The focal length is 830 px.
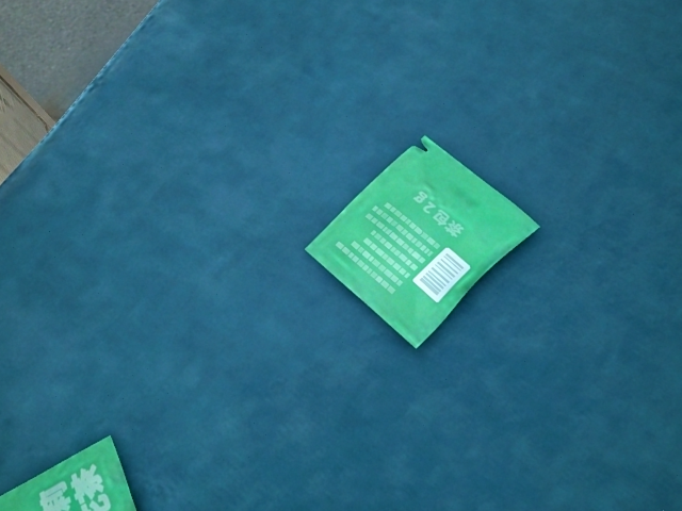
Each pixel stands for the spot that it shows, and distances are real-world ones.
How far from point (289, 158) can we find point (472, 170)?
0.107 meters

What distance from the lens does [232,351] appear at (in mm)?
447

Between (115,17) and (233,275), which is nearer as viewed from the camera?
(233,275)

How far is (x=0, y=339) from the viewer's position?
468mm

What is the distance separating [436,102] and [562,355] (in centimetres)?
16.5

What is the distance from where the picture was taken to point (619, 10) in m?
0.493

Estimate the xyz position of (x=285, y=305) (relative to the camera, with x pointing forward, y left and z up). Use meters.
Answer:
(0.453, 0.031, -0.027)

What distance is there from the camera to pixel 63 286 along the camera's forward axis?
0.474m

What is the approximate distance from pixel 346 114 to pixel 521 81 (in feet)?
0.344

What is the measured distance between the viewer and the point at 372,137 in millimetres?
483

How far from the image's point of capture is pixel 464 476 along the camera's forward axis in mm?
408

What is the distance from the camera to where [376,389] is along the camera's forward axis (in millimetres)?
430

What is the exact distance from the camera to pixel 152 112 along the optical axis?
20.06 inches

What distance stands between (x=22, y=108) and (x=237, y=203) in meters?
0.897

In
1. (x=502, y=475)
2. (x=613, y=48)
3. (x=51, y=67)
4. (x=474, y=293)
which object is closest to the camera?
(x=502, y=475)

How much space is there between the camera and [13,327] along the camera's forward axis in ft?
1.539

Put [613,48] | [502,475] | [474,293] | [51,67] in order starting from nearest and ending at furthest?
1. [502,475]
2. [474,293]
3. [613,48]
4. [51,67]

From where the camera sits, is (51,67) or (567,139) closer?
(567,139)

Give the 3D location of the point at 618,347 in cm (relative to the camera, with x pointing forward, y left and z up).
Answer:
(42.1, -14.3, -4.7)

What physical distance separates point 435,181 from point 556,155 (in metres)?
0.071

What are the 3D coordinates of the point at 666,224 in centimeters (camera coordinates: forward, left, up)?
(44.1, -17.6, 1.7)

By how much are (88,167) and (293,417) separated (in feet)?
0.657

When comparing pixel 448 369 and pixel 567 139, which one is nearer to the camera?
pixel 448 369
